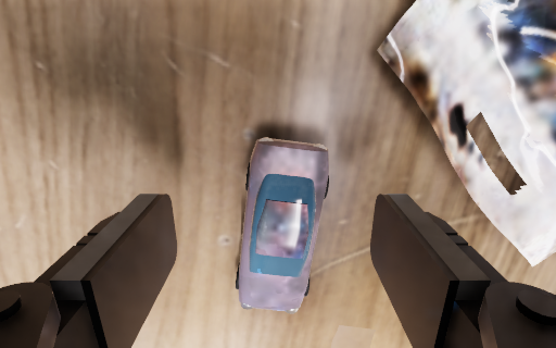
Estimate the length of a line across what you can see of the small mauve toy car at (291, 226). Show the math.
Real size ≈ 2.7 cm
Endpoints: (244, 222), (318, 229)
Size in pixels = √((318 − 244)² + (229 − 222)²) = 74 px
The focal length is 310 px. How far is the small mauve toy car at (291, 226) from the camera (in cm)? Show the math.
Distance from the camera = focal length × real size / size in pixels = 310 × 2.7 / 74 = 11.3 cm
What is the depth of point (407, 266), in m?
0.07
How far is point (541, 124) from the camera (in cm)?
10.8
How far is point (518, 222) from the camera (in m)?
0.11
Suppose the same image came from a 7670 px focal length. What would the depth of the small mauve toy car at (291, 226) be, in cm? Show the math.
Distance from the camera = focal length × real size / size in pixels = 7670 × 2.7 / 74 = 279.9 cm
